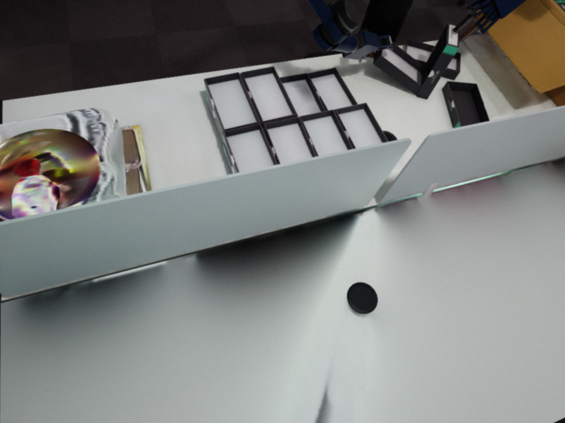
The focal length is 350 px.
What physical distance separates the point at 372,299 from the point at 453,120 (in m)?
0.673

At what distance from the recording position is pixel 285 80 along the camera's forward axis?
1128mm

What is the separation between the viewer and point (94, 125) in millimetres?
805

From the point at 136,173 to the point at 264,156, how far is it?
322 mm

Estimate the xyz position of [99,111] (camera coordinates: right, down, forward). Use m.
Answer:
(-0.431, -0.235, 0.837)

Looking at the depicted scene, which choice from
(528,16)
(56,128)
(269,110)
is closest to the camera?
(56,128)

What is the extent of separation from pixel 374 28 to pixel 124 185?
115.4cm

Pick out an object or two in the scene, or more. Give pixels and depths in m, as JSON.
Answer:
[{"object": "open black box", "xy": [323, 124], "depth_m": 1.018}, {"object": "dark box", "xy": [441, 59], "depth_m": 1.065}, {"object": "black disc", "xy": [361, 297], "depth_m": 0.850}]

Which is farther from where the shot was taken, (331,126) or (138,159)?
(331,126)

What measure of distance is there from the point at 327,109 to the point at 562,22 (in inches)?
32.32

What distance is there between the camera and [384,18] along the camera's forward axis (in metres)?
1.356

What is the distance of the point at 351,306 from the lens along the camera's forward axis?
0.838 m

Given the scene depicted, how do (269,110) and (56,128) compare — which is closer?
(56,128)

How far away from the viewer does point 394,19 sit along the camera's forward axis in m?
1.355

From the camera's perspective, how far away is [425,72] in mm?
1221

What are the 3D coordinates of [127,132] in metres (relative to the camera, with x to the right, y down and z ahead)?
(-0.401, -0.205, 0.922)

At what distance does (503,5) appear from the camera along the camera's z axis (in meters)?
1.000

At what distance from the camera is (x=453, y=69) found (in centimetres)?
126.7
